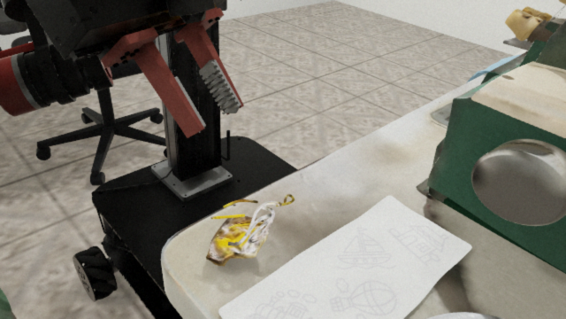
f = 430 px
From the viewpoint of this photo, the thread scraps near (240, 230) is 35.2 cm away.
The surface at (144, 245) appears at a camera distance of 103.0 cm.
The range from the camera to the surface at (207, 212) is 114.3 cm.
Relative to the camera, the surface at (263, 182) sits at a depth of 126.7 cm.
